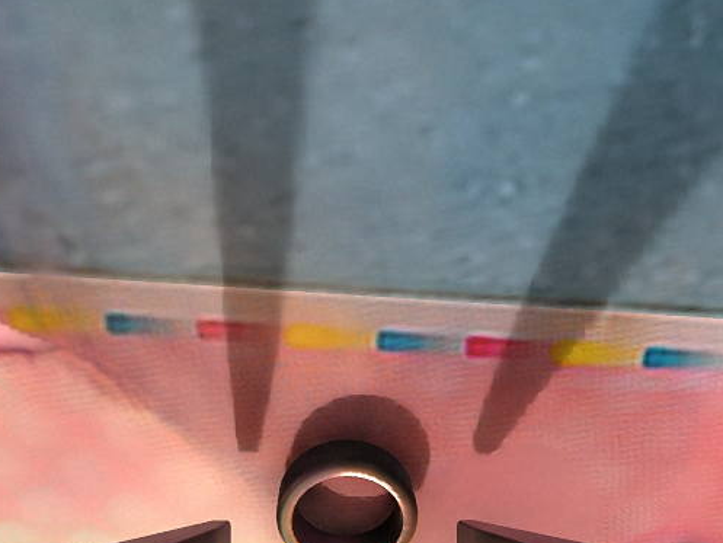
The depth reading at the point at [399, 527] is 11.2 centimeters.
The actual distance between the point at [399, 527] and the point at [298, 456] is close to 2.8 centimeters.
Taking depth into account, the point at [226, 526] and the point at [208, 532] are 1.3 centimeters apart.
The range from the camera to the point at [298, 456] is 11.2 centimeters.
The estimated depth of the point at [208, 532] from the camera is 8.7 centimeters.
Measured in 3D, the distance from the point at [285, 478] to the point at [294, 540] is 1.4 centimeters.
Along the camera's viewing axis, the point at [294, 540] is 10.9 centimeters out.
